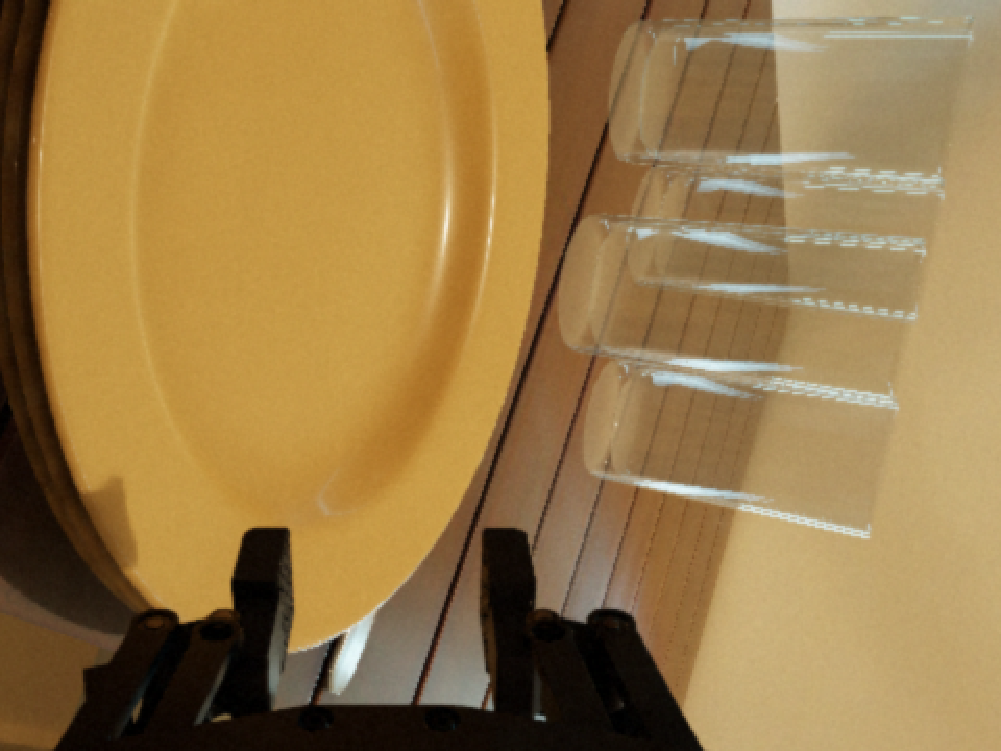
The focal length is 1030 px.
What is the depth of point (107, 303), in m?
0.191
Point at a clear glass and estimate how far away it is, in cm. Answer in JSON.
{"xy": [637, 286], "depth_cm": 46.8}
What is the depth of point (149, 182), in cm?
21.5
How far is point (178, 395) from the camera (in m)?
0.235
